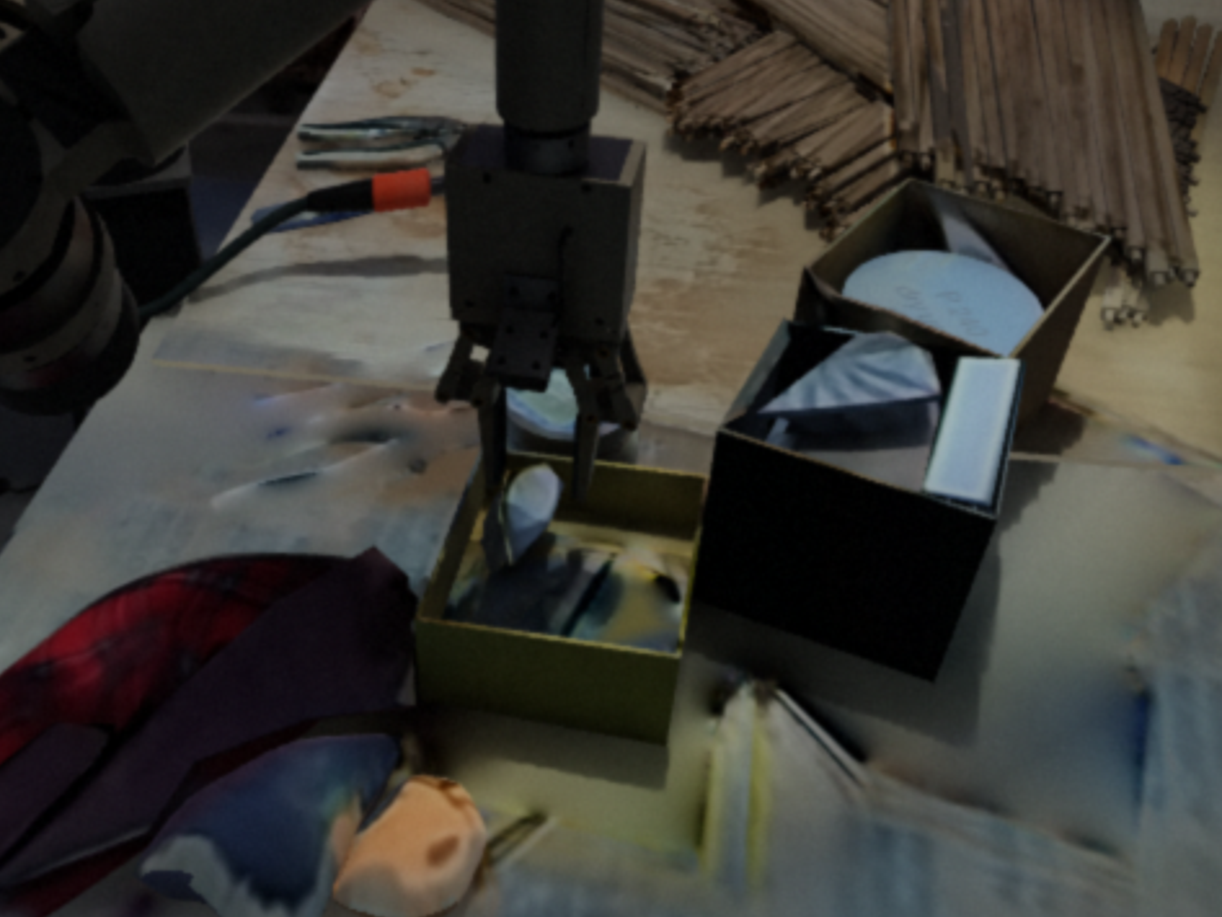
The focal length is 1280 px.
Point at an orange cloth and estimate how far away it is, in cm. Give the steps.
Location: (383, 858)
Opposite edges: (362, 828), (472, 877)
Apparent span = √((472 − 362)² + (877 − 828)²) = 120 px
True span ≈ 5.6 cm
Distance from the camera = focal length × true span / apparent span = 1280 × 5.6 / 120 = 59.7 cm
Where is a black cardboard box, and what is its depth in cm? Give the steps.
Location: (778, 507)
Opposite edges: (711, 473), (994, 524)
Apparent span = √((994 − 711)² + (524 − 473)²) = 288 px
True span ≈ 13.5 cm
Distance from the camera = focal length × true span / apparent span = 1280 × 13.5 / 288 = 60.0 cm
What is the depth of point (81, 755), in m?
0.615
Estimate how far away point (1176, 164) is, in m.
0.969
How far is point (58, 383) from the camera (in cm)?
52.4
